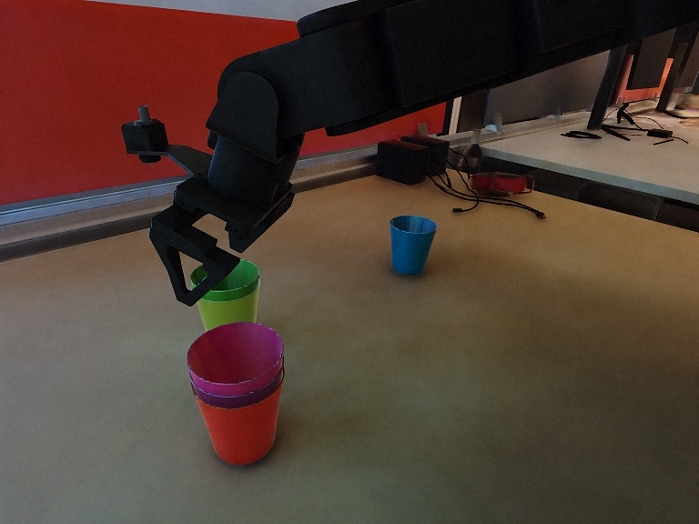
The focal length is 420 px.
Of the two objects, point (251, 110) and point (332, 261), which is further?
point (332, 261)

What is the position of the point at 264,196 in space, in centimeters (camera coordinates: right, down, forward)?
(-6.9, -5.4, 34.1)

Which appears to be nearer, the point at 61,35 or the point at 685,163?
the point at 61,35

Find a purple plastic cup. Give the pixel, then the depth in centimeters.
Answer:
[245, 400], 32.8 centimeters

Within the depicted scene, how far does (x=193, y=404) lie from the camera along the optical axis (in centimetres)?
43.8

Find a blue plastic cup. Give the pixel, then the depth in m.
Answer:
(420, 238), 0.665 m

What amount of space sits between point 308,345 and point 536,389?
0.28 meters

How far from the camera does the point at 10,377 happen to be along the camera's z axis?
0.46 m

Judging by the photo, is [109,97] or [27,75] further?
[109,97]

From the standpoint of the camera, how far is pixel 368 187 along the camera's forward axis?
3.739ft

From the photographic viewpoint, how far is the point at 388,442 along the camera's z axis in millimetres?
408

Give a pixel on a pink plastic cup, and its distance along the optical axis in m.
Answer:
[222,358], 0.386 m

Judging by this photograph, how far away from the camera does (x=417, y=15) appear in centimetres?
27.4

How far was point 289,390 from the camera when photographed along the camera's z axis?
46.2cm

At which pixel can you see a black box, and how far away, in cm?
(394, 152), 117.3 cm

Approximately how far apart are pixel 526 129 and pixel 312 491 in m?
1.99

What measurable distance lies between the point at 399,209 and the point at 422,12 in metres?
0.73

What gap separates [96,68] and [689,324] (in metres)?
1.04

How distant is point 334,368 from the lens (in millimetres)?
497

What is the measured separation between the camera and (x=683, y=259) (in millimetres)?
824

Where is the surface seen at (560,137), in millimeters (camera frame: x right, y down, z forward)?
(950, -560, 1882)

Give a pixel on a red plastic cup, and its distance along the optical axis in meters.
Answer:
(250, 433), 0.353 meters
